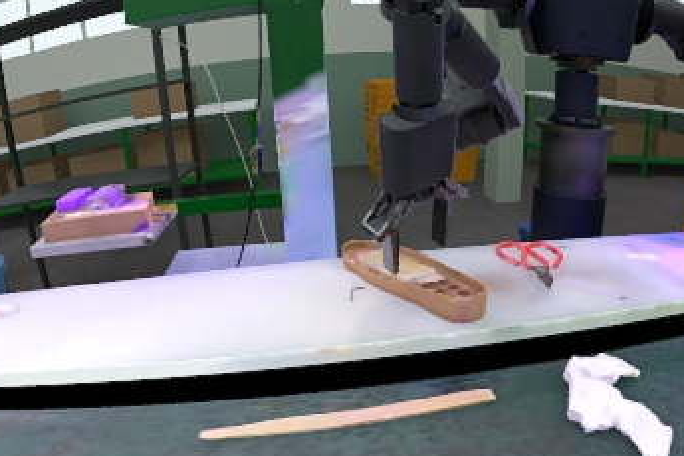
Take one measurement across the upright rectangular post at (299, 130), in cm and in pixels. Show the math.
True size ≈ 9.1 cm
Edge pixels: (275, 132), (330, 128)
Apparent size = √((330 − 275)² + (132 − 128)²) = 55 px
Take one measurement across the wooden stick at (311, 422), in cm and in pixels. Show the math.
True size ≈ 30.2 cm
Edge pixels: (206, 439), (493, 395)
Apparent size = √((493 − 206)² + (439 − 395)²) = 290 px
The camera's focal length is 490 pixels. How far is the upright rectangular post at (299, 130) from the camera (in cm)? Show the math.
Distance = focal length × true size ÷ apparent size = 490 × 9.1 ÷ 55 = 81.1 cm
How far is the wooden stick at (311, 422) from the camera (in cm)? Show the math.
Distance = focal length × true size ÷ apparent size = 490 × 30.2 ÷ 290 = 51.0 cm
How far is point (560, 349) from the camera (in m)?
0.57
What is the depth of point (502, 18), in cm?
82.0
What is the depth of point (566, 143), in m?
0.91
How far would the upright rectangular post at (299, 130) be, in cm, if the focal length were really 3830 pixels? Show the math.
Distance = focal length × true size ÷ apparent size = 3830 × 9.1 ÷ 55 = 633.7 cm
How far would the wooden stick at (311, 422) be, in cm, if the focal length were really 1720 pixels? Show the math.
Distance = focal length × true size ÷ apparent size = 1720 × 30.2 ÷ 290 = 179.1 cm
